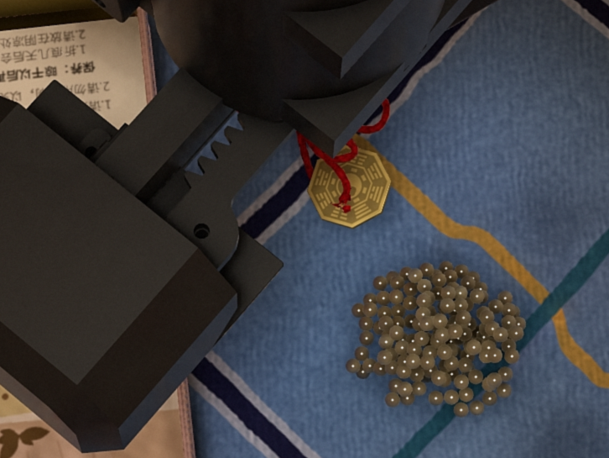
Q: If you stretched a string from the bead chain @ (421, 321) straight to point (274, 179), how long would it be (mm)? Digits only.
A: 69
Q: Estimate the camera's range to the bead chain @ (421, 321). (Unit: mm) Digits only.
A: 674
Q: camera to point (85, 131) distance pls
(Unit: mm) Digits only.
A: 468
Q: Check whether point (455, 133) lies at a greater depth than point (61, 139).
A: yep
